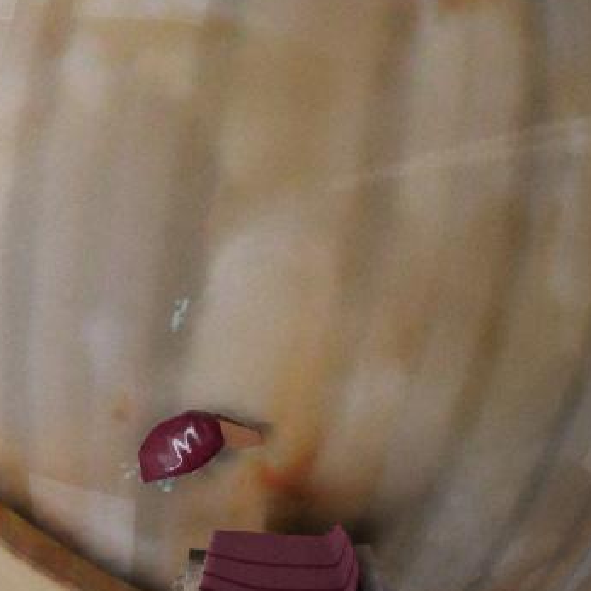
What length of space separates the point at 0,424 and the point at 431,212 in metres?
0.126

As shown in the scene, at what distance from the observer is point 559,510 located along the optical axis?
0.408ft

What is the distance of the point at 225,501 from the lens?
0.106 m

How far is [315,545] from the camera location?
0.089 metres

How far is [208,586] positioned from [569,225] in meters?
0.123

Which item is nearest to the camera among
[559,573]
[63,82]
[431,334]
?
[63,82]

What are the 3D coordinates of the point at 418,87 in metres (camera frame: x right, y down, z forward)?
(0.030, -0.047, 0.088)

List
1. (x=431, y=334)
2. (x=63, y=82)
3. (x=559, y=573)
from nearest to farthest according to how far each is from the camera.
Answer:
1. (x=63, y=82)
2. (x=431, y=334)
3. (x=559, y=573)

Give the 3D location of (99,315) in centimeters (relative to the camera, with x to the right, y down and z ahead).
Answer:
(-4.5, 0.5, 9.1)

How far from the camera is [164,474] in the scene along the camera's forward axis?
9.5 centimetres

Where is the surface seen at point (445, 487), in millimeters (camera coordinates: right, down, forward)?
(45, 57, 113)

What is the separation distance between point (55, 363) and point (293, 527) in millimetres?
79

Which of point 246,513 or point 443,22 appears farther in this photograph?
point 246,513

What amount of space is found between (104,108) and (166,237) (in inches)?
1.30

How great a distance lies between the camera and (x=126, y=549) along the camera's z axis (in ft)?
0.352

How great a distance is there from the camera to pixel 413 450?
0.108 metres

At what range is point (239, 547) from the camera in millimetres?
84

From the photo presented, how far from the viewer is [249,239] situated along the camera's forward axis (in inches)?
3.61

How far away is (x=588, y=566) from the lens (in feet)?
0.457

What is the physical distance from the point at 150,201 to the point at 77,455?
70 millimetres

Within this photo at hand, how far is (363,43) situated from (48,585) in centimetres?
16.8

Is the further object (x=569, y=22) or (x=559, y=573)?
(x=559, y=573)
